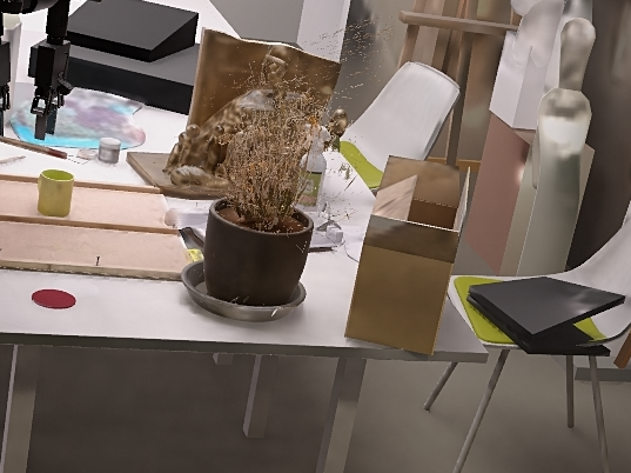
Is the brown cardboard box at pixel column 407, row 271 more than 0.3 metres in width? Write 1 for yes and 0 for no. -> 0
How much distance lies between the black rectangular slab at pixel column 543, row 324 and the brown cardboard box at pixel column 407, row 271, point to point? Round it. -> About 1.0 metres
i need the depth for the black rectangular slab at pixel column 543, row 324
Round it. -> About 4.0 metres
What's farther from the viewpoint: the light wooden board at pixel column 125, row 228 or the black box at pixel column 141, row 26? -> The black box
